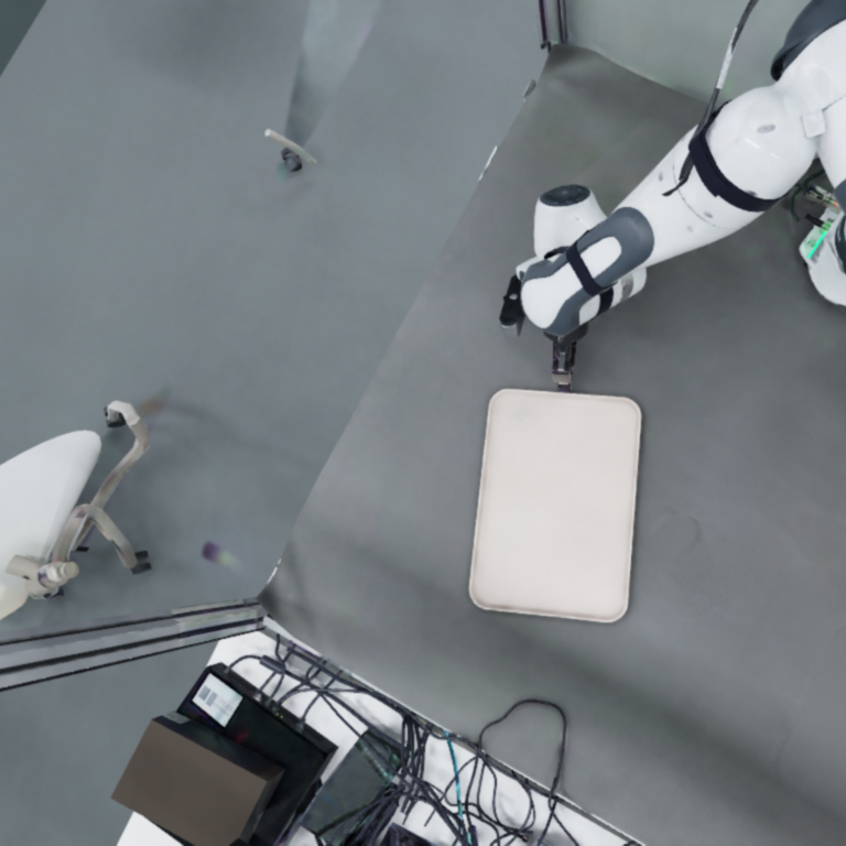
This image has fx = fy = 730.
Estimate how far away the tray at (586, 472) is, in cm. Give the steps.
Physical span ~ 37.9 cm
Edge pixels: (547, 615), (564, 393)
Span in pixels = sqrt((564 - 547)**2 + (615 - 393)**2) = 223 px
Distance = focal length * physical span / span in pixels = 730 * 37.9 / 223 = 124.1 cm
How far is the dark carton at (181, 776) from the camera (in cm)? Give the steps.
Physical span ~ 22.3 cm
Edge pixels: (134, 751), (260, 818)
Span in pixels = sqrt((260 - 134)**2 + (818 - 751)**2) = 143 px
Distance = focal length * physical span / span in pixels = 730 * 22.3 / 143 = 113.8 cm
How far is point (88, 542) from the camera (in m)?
2.097
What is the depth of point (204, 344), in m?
2.167
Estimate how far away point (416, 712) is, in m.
1.218
